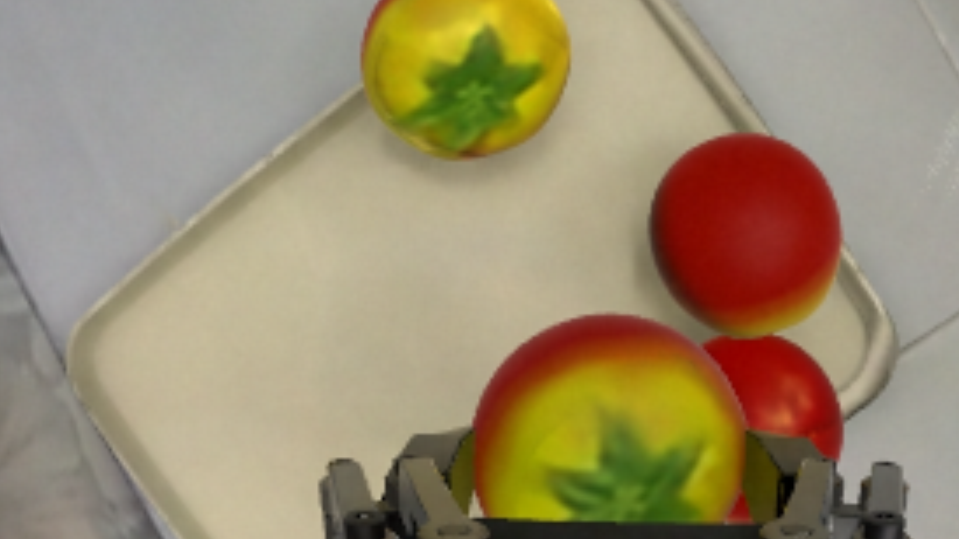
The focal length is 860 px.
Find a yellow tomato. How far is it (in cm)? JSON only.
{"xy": [495, 61], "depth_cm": 26.9}
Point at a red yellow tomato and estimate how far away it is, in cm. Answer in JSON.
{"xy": [743, 239], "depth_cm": 26.3}
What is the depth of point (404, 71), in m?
0.269
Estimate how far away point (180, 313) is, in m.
0.345
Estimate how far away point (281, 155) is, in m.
0.327
